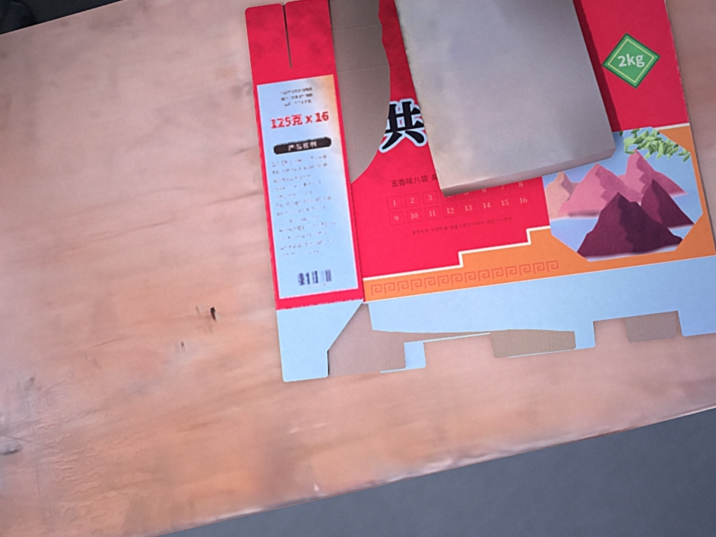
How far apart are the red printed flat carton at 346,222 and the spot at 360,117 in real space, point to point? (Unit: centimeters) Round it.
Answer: 12
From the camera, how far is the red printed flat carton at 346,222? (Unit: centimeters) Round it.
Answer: 82
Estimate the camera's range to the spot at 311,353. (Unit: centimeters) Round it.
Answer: 81
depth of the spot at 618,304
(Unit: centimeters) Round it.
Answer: 78
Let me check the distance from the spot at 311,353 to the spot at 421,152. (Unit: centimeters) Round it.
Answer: 24
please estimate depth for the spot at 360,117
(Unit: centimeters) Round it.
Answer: 83
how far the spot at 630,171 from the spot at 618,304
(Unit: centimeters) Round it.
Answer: 14
